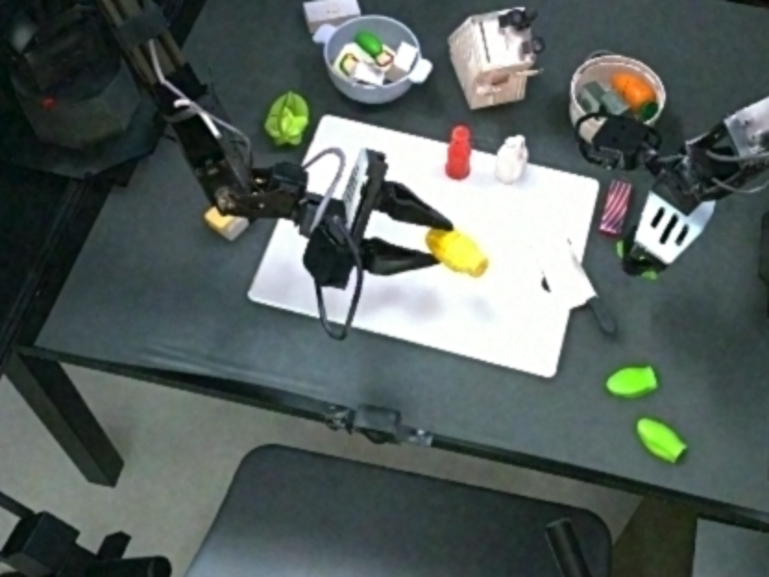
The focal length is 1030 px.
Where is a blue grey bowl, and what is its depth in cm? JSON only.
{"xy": [331, 37], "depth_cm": 129.3}
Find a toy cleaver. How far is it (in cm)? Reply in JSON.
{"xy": [562, 267], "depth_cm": 120.1}
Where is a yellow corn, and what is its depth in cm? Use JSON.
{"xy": [440, 243], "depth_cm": 110.0}
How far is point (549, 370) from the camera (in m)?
1.136
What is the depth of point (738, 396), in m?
1.145
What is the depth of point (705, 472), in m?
1.097
